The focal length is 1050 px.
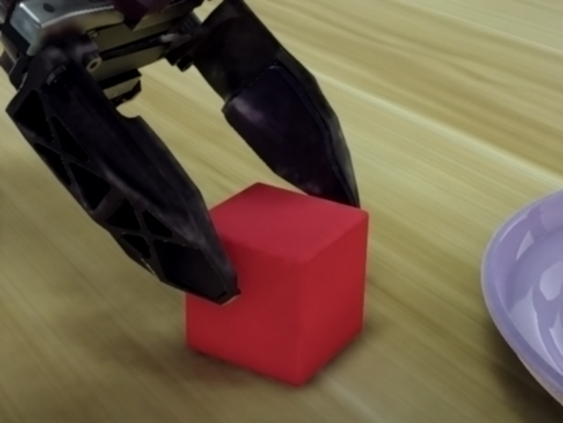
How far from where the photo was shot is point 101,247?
1.199ft

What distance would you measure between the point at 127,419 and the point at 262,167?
0.584ft

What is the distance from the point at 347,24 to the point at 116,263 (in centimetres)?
33.8

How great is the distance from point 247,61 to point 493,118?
196 millimetres

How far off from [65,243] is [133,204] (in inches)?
4.28

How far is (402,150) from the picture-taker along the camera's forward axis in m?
0.456

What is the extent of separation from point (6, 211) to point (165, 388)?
0.134 metres

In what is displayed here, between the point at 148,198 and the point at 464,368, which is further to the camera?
the point at 464,368

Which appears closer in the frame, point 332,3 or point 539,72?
point 539,72

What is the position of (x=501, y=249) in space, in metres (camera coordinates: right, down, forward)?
(0.068, 0.012, 0.323)

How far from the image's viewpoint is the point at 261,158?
338 mm

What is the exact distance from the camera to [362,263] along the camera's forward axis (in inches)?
12.01

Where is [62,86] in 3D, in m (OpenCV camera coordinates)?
(-0.057, -0.032, 0.272)

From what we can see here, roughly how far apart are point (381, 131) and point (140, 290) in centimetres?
17.7

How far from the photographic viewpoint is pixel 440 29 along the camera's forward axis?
644mm

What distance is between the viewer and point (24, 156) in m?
0.441

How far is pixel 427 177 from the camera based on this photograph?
0.429 m

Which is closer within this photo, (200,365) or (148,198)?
(148,198)

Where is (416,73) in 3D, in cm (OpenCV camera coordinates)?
(7.2, -7.3, 55.9)

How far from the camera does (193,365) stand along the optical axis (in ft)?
0.981

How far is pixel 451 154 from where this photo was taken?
0.452 m

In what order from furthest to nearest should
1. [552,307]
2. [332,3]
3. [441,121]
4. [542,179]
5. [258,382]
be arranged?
[332,3] > [441,121] > [542,179] > [552,307] > [258,382]

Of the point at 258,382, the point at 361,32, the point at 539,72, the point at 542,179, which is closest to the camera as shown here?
the point at 258,382
